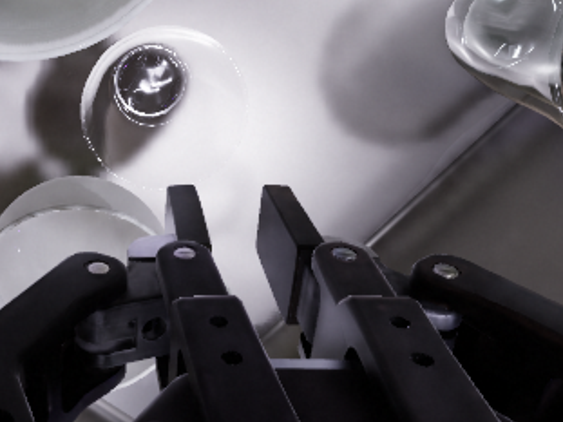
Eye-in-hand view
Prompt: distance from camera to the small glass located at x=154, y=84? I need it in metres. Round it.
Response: That's 0.32 m.

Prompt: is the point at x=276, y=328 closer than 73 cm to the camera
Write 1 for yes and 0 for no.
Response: 1

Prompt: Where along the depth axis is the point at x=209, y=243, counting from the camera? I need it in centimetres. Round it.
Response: Somewhere near 14 cm.

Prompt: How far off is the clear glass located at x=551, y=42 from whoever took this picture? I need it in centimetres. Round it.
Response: 25 cm from the camera.

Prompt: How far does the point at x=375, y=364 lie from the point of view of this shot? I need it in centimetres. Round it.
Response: Close to 10 cm.

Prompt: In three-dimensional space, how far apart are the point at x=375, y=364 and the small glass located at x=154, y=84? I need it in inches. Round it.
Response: I'd say 10 in.

